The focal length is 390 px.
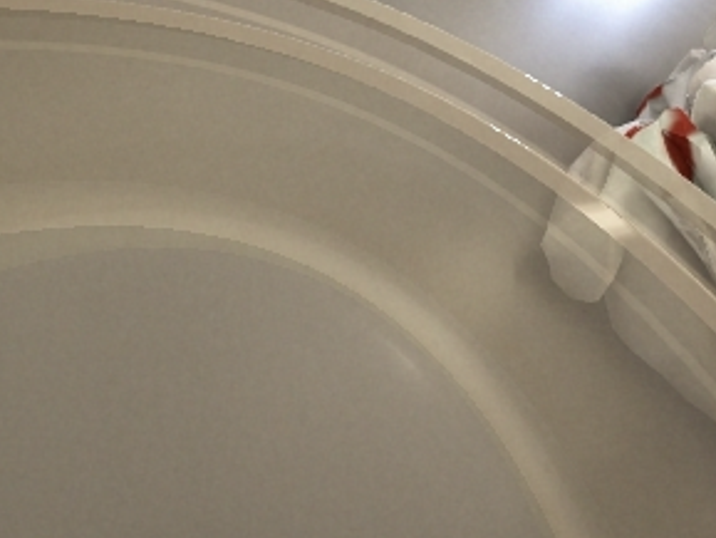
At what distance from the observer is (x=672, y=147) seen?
3.37 inches

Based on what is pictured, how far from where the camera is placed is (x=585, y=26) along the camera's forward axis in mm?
166

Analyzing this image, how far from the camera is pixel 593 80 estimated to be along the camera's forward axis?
0.15m

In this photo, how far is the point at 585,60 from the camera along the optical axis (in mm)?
157

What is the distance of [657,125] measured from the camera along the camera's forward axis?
3.49 inches

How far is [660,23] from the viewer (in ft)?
0.56

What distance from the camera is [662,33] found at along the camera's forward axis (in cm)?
16.6
